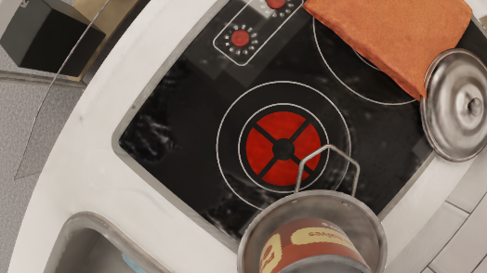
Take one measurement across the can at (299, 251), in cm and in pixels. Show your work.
Real span ≈ 5.4 cm
Edges: (260, 262), (349, 239)
Span in the image = √((349 - 260)² + (262 - 239)²) = 92 px
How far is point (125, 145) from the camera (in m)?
0.189
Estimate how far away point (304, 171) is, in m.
0.192
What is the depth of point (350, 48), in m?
0.177
